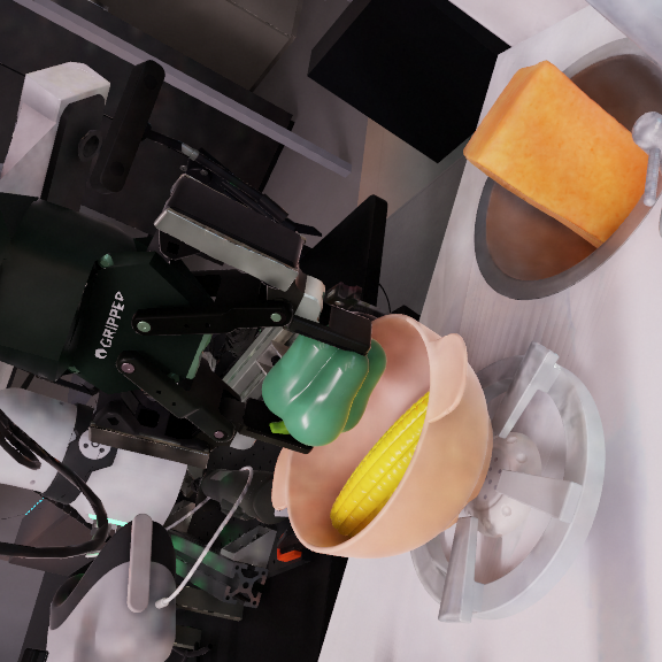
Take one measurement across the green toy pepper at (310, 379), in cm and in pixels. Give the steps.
Actual span: about 4.8 cm
Opposite edges: (276, 363), (366, 407)
Span in pixels = sqrt((366 - 276)^2 + (407 - 363)^2) = 100 px
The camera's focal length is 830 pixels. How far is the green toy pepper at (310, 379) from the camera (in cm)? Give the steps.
Depth = focal length * actual span / span in pixels = 830 * 4.8 / 100 = 39.8 cm
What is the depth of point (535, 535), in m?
0.386
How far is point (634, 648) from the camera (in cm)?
31.9
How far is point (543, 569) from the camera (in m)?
0.358
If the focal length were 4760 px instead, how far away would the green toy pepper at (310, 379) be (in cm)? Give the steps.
Depth = focal length * actual span / span in pixels = 4760 * 4.8 / 100 = 228.5 cm
